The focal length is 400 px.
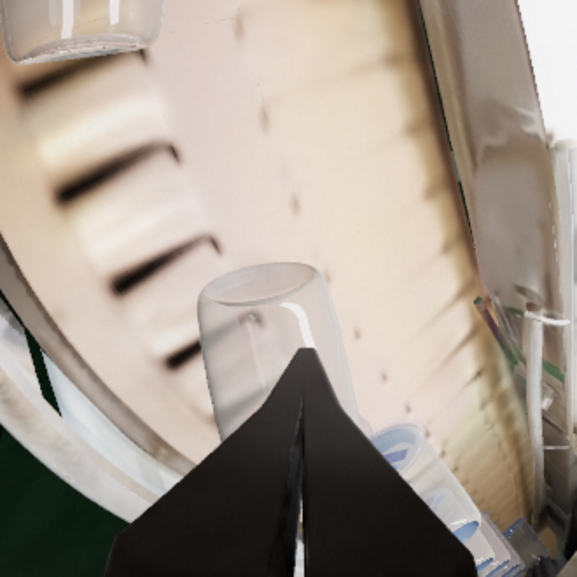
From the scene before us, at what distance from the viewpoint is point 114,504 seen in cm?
13.1

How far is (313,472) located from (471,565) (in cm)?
2.6

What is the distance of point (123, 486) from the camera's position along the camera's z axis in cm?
13.4

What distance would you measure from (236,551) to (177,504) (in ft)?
0.037

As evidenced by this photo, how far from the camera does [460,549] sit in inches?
1.44

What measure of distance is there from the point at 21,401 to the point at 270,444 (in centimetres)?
9.2

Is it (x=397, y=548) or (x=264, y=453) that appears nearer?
(x=397, y=548)

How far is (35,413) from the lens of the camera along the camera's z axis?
0.354 feet

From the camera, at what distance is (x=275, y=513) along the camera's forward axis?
4.5 centimetres

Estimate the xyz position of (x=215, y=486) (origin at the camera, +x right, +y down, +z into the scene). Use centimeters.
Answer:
(-1.0, 2.7, 5.0)

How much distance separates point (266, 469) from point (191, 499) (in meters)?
0.012

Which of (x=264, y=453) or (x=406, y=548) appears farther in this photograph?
(x=264, y=453)

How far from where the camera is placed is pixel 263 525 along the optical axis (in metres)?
0.043

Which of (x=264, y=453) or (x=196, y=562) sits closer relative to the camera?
(x=196, y=562)

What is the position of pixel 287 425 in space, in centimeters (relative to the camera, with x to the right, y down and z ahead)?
(0.0, 2.4, 6.7)

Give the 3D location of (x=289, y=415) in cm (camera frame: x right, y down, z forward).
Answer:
(0.0, 2.3, 7.0)

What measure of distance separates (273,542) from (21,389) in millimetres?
105

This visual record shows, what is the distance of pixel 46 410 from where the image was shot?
0.113 metres

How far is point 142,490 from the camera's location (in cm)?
14.4

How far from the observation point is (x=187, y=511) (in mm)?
45
